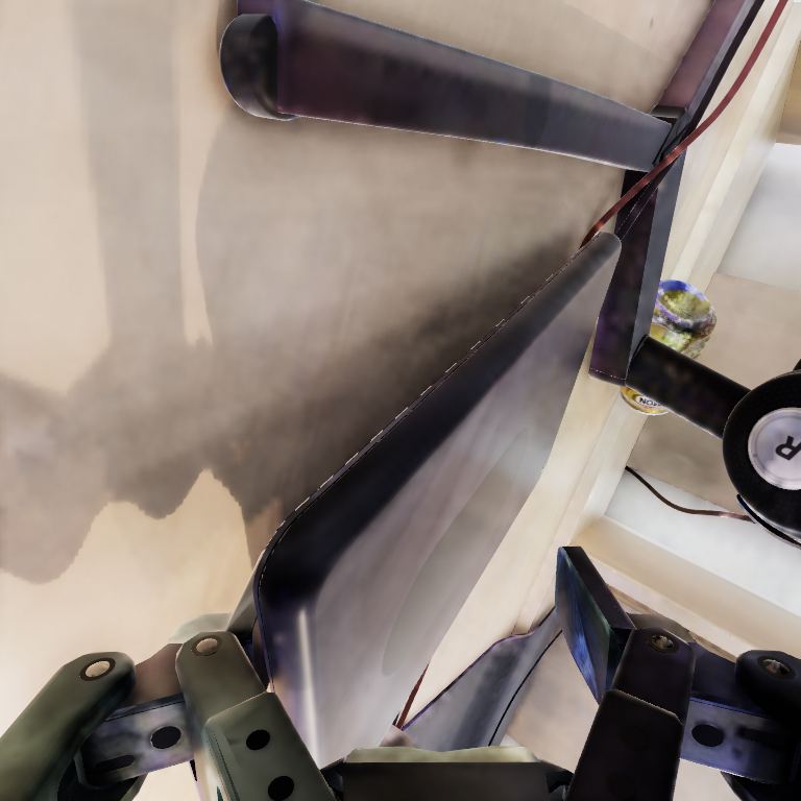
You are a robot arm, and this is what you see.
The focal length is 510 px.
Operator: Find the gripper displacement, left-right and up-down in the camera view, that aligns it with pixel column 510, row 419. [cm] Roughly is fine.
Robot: Just 3 centimetres to the right and 3 centimetres up.
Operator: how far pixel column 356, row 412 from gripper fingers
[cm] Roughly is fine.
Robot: Around 5 centimetres, I'd say.
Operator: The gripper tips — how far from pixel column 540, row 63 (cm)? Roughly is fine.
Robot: That's about 17 centimetres.
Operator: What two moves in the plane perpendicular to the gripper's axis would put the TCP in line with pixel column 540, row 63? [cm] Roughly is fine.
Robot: The in-plane displacement from the gripper axis to pixel column 540, row 63 amounts to 4 centimetres to the right and 16 centimetres up.
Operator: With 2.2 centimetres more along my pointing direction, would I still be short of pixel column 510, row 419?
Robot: Yes.
